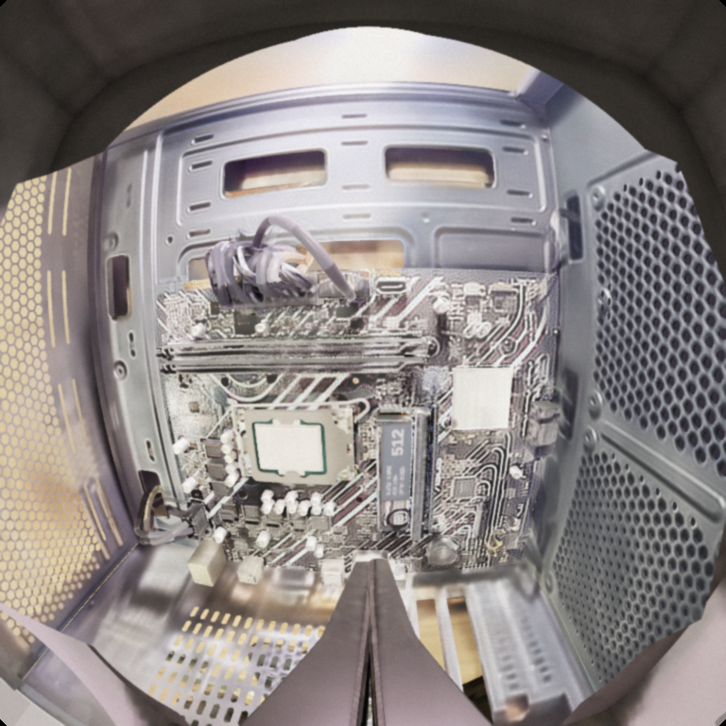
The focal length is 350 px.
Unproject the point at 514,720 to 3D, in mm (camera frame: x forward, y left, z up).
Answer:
(94, -74, -174)

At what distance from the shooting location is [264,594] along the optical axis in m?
0.196

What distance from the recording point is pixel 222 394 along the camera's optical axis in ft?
0.653

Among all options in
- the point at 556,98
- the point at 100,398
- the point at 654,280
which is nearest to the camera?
the point at 654,280

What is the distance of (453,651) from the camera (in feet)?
0.483

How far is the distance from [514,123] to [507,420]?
0.183 meters

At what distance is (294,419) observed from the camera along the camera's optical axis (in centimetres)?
19.2

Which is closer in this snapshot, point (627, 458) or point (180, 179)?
point (627, 458)

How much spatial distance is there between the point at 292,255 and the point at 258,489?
0.479 feet

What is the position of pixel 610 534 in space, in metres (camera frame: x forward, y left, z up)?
(0.126, -0.119, -0.083)

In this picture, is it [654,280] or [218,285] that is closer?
[654,280]

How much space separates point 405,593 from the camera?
20.0cm

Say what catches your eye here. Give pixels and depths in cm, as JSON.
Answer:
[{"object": "bundled power cable", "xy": [216, 271], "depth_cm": 15.2}, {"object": "thick round cable", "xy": [306, 242], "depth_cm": 12.8}, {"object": "computer case", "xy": [585, 388], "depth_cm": 16.3}]

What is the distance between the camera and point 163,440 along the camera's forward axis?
21.7 cm

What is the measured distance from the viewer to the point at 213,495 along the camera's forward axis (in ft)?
0.702

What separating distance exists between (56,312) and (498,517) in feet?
1.063

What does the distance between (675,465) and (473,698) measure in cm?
41.6

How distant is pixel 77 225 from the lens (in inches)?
6.85
